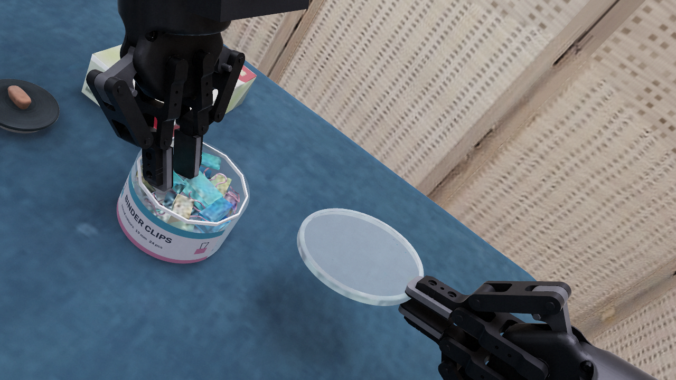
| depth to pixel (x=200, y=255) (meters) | 0.46 |
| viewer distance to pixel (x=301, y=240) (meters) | 0.40 |
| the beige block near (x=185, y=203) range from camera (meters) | 0.44 |
